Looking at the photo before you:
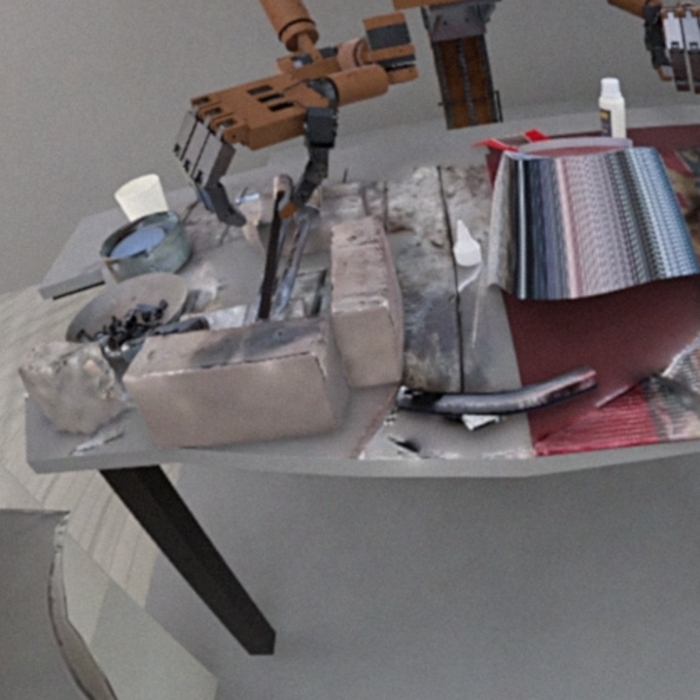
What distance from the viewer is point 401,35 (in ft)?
2.614

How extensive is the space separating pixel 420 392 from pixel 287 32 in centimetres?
82.4

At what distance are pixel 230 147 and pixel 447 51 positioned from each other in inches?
37.37

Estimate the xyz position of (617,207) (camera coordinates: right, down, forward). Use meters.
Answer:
(0.322, -0.172, 0.655)

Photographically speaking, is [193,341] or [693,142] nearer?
[193,341]

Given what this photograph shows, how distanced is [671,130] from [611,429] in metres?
0.842

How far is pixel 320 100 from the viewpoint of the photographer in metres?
0.749

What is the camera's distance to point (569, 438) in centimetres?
57.3

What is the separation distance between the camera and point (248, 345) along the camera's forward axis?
61.0 cm

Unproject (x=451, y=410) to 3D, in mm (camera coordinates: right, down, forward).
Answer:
(105, 62, 611)

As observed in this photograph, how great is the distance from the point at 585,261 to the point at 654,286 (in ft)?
0.548

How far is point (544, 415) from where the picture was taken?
23.77 inches

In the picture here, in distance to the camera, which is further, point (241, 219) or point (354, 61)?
point (354, 61)

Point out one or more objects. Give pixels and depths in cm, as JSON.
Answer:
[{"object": "sooty brick", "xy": [297, 391], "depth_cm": 60.9}]

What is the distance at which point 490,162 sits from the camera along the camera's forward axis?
3.566ft

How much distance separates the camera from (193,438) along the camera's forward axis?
26.20 inches

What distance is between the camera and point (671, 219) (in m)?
0.668

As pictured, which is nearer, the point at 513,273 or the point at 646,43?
the point at 513,273
